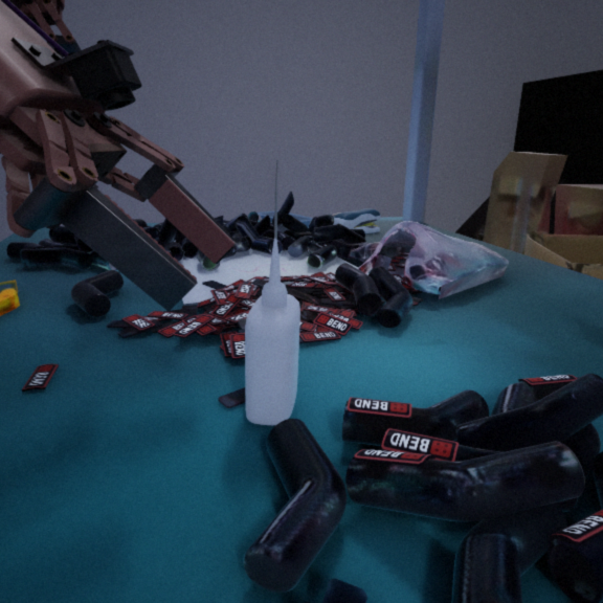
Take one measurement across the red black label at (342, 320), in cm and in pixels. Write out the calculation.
Physical span ≈ 3.9 cm
Endpoints: (321, 312), (360, 327)
Span in the image = √((360 - 321)² + (327 - 312)²) = 42 px
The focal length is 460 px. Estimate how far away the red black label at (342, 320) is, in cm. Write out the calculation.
Depth = focal length · physical span / span in the image = 460 · 3.9 / 42 = 42.7 cm
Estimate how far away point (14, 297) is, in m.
0.437
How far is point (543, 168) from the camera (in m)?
1.838
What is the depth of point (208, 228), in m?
0.298
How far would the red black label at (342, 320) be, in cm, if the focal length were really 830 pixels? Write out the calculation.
Depth = focal length · physical span / span in the image = 830 · 3.9 / 42 = 77.1 cm
